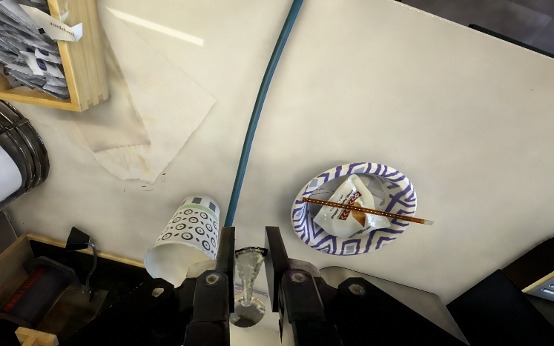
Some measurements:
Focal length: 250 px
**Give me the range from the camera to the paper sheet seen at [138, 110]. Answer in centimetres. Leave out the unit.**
28.8

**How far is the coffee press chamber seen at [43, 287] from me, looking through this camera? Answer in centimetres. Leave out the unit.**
35.1

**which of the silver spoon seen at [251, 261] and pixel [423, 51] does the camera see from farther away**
pixel [423, 51]

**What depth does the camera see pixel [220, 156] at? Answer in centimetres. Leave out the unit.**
32.8

